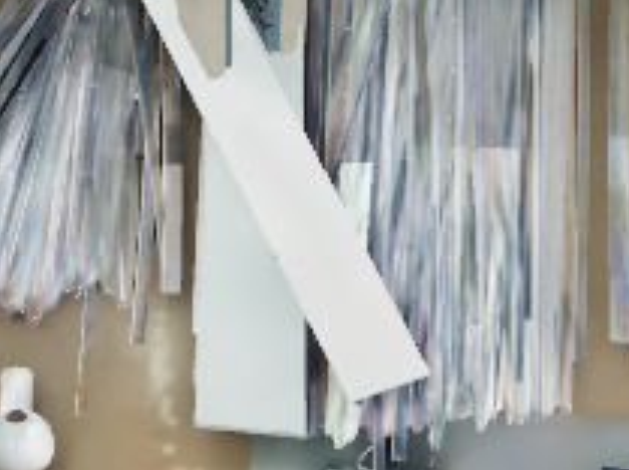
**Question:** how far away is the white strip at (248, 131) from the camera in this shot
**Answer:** around 136 centimetres

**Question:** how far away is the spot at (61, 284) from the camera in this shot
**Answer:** around 135 centimetres

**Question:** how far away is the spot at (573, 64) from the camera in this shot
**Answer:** around 139 centimetres

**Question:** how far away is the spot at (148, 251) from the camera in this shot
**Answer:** around 136 centimetres

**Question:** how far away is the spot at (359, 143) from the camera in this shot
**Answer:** around 137 centimetres

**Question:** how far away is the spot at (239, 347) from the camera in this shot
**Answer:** around 133 centimetres

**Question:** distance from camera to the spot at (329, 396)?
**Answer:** around 133 centimetres

